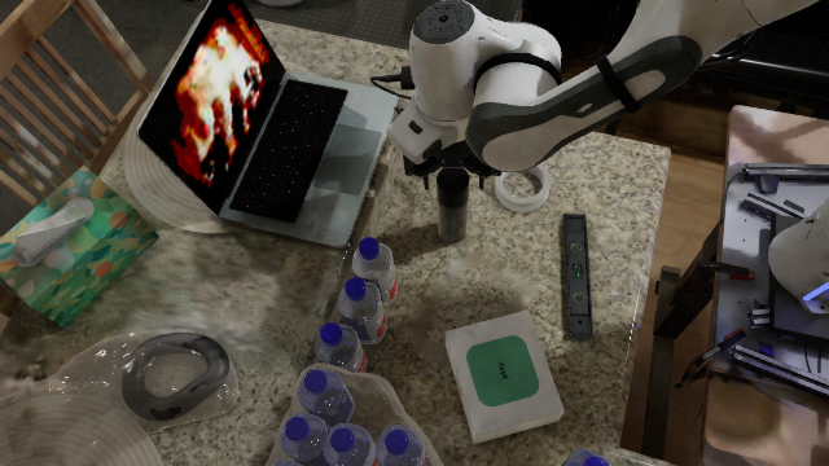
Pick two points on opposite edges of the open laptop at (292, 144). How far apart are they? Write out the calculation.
Real span ≈ 34.4 cm
Opposite edges: (167, 73), (368, 187)
Span in pixels = √((368 - 167)² + (187 - 73)²) = 231 px
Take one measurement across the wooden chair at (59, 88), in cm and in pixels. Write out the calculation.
Real span ≈ 26.3 cm
Opposite edges: (28, 122), (115, 28)
Span in pixels = √((115 - 28)² + (122 - 28)²) = 128 px
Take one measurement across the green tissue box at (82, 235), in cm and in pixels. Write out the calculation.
Real span ≈ 19.3 cm
Opposite edges: (19, 296), (121, 198)
Span in pixels = √((121 - 19)² + (296 - 198)²) = 141 px
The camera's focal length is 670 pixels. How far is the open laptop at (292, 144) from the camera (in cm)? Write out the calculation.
Distance = focal length · real span / span in pixels = 670 · 34.4 / 231 = 99.8 cm
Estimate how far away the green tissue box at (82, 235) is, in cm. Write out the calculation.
Distance = focal length · real span / span in pixels = 670 · 19.3 / 141 = 91.7 cm
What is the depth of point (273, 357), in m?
0.974
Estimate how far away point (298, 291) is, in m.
1.021
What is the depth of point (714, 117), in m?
2.306
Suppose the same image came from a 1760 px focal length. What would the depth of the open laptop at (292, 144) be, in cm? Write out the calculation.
Distance = focal length · real span / span in pixels = 1760 · 34.4 / 231 = 262.1 cm
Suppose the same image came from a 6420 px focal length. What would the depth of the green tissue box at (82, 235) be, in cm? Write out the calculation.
Distance = focal length · real span / span in pixels = 6420 · 19.3 / 141 = 878.8 cm
